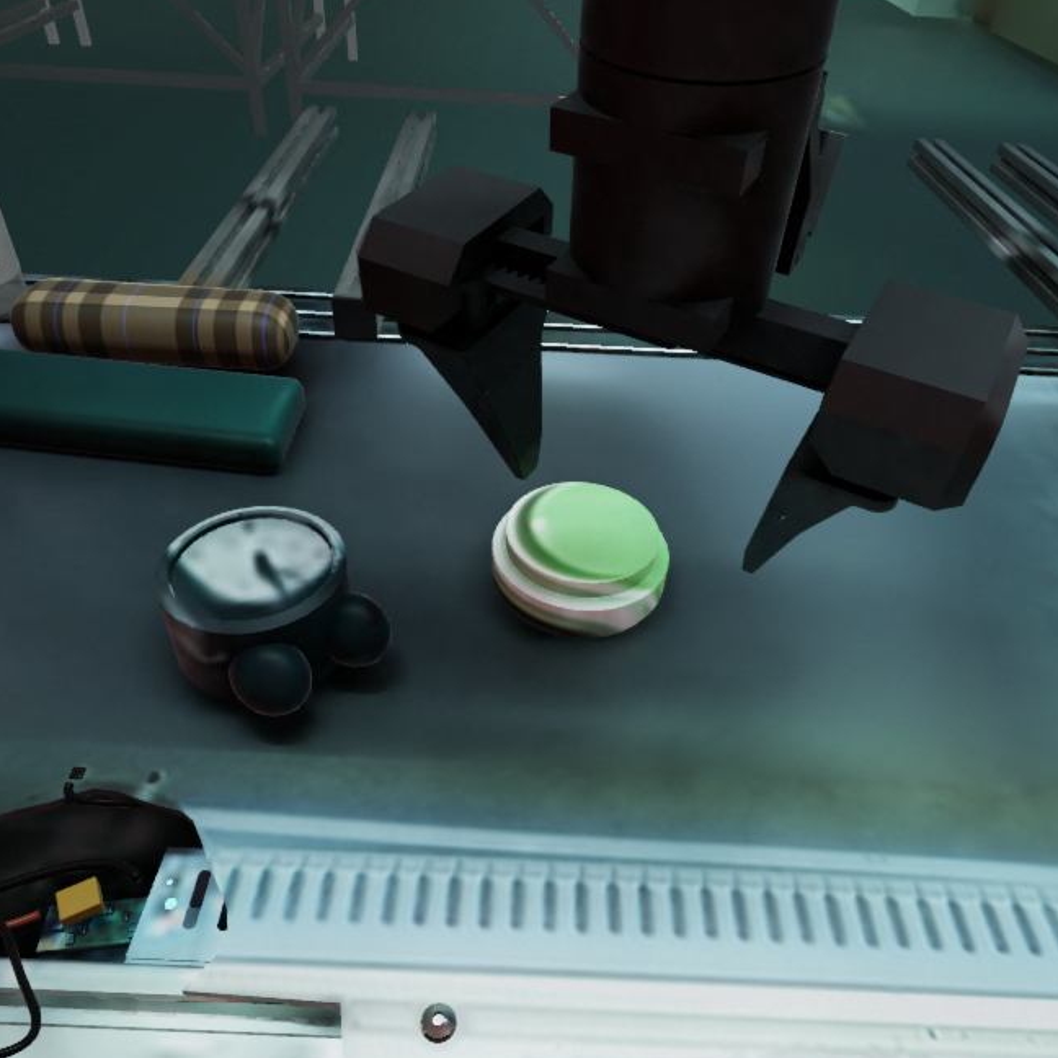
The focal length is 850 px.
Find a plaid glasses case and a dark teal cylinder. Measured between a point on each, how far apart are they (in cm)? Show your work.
Plaid glasses case: pixel (54, 317), depth ≈ 51.9 cm
Dark teal cylinder: pixel (284, 629), depth ≈ 32.5 cm
Gap across the image ≈ 25.7 cm
Depth gap = 51.9 - 32.5 = 19.4 cm
Total distance = √(gap across the image² + depth gap²) = √(25.7² + 19.4²) = 32.2 cm
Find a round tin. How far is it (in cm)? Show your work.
Location: (570, 577)
Edge pixels: (493, 545), (665, 574)
Apparent span = √((665 - 493)² + (574 - 545)²) = 174 px
Actual span ≈ 8.1 cm
Distance = focal length × actual span / apparent span = 850 × 8.1 / 174 = 39.6 cm
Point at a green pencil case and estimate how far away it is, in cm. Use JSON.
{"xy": [22, 415], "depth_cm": 46.1}
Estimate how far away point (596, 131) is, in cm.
19.5
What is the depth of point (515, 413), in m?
0.298
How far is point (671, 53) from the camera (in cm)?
17.6
